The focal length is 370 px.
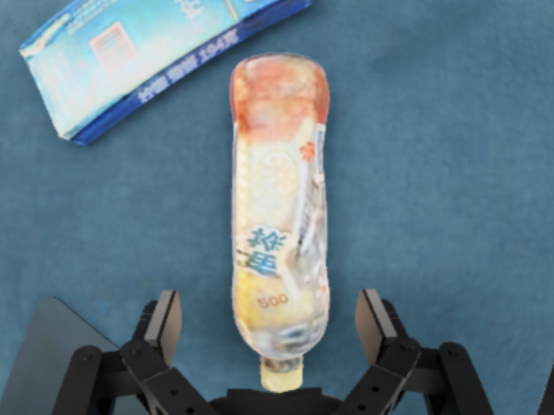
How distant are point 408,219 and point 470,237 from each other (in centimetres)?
6.0

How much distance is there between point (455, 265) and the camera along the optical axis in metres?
0.27

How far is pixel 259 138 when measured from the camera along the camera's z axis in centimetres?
20.7

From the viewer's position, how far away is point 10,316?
0.877ft

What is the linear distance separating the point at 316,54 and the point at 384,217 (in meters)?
0.14

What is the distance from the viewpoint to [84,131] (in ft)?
0.79

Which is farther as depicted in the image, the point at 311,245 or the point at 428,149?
the point at 428,149

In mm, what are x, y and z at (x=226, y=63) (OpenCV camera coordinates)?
(-38, -109, 261)

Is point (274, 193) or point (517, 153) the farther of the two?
point (517, 153)

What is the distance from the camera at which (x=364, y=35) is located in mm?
263

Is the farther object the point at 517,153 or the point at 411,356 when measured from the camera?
the point at 517,153

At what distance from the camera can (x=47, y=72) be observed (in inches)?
8.83

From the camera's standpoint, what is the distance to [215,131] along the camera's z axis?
26.4 cm

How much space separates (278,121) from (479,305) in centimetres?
23.1

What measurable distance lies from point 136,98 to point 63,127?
5.8cm

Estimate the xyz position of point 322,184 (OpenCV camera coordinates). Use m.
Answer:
(0.028, -0.014, 0.222)

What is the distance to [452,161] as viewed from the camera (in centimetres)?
26.9
